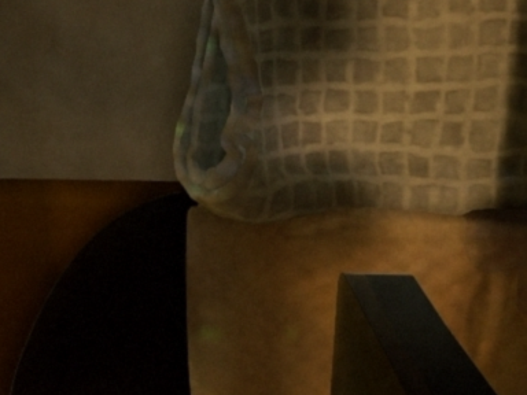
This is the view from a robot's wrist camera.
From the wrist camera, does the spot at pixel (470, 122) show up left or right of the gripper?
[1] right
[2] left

[1]

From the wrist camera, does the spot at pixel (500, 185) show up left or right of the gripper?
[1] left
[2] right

[2]

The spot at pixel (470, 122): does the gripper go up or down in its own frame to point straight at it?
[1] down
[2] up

[1]

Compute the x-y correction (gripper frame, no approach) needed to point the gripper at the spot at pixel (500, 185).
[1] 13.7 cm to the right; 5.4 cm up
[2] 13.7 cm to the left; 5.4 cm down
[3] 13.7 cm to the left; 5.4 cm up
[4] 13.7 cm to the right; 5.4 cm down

[4]

